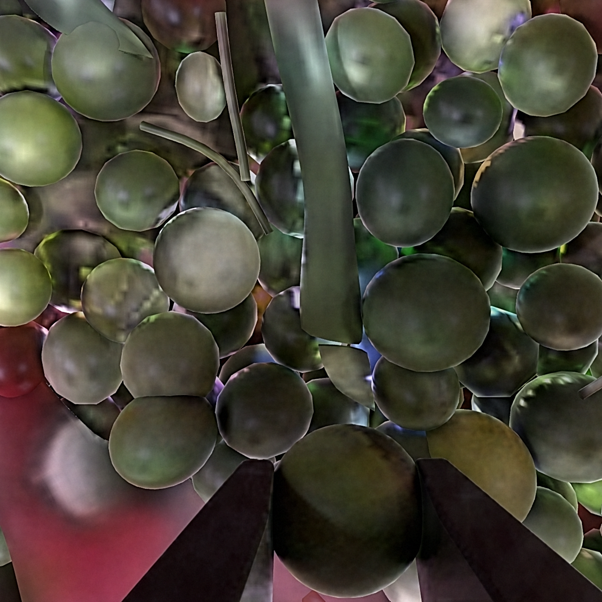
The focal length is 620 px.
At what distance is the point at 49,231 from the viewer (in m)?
0.144

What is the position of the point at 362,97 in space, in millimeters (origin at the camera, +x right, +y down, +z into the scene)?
(12, -40, 121)

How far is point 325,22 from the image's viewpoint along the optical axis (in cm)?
13.8

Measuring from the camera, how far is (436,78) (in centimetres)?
14.6

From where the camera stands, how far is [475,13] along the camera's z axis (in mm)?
121

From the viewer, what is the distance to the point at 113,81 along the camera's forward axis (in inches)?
4.66

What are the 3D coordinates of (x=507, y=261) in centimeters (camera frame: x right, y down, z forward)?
(4.6, -0.9, 13.6)

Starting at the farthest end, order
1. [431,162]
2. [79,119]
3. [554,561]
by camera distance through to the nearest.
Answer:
[79,119]
[431,162]
[554,561]

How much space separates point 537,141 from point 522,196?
1.2cm

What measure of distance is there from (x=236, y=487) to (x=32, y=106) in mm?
87

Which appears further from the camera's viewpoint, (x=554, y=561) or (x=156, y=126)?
(x=156, y=126)

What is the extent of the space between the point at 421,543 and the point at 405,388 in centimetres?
4.2

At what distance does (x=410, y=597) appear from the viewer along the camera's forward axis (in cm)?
12.6

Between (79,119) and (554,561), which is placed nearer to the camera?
(554,561)

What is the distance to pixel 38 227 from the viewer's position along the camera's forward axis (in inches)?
5.66

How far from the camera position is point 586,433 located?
0.387 feet

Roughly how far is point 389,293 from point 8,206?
0.085 m
